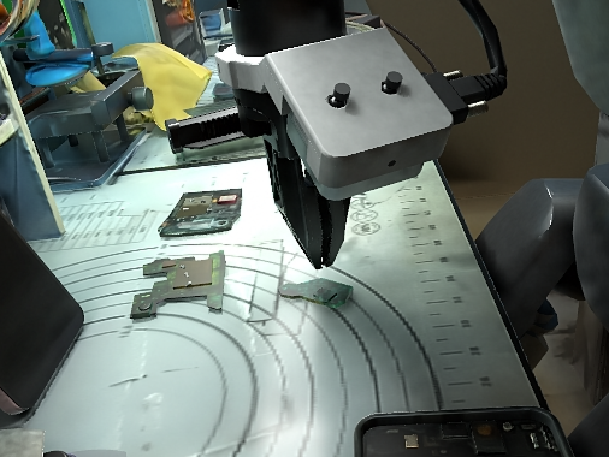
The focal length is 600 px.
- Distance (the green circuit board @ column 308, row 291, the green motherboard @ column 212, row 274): 0.064 metres
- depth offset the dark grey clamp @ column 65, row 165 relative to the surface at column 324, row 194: 0.340 metres
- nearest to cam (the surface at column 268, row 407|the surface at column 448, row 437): the surface at column 448, row 437
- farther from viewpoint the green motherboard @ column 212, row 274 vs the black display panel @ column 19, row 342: the green motherboard
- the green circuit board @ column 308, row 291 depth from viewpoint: 0.322 metres
